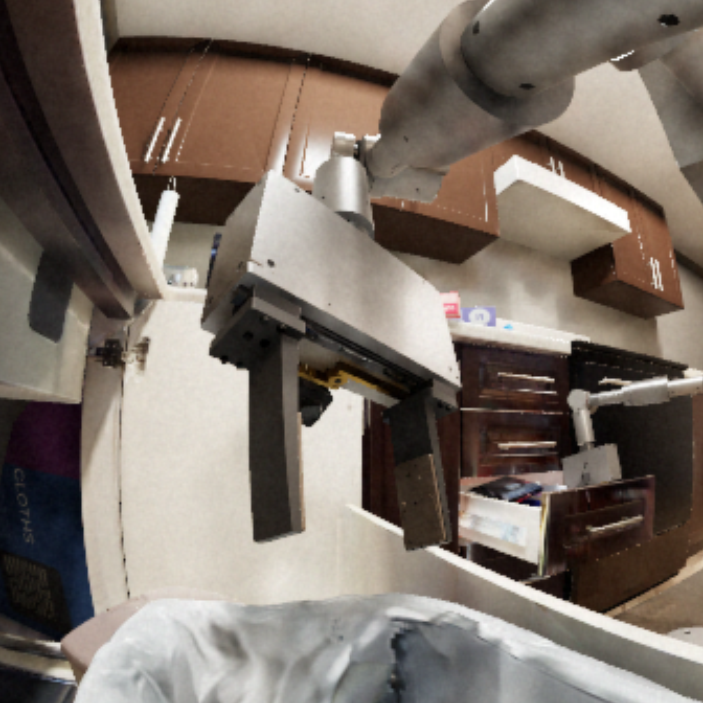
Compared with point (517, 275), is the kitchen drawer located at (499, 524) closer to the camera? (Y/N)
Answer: Y
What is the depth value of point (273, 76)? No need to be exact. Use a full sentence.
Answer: The distance from the camera to point (273, 76) is 133 centimeters.
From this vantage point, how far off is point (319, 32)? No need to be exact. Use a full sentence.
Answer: The distance from the camera to point (319, 32) is 131 centimeters.
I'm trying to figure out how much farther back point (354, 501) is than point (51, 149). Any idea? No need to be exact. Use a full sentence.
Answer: In this image, point (354, 501) is behind point (51, 149) by roughly 47 centimeters.
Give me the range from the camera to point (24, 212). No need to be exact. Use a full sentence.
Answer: The camera sees point (24, 212) at a depth of 30 centimeters.
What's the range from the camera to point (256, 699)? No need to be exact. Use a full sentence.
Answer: Seen from the camera, point (256, 699) lies at a depth of 17 centimeters.
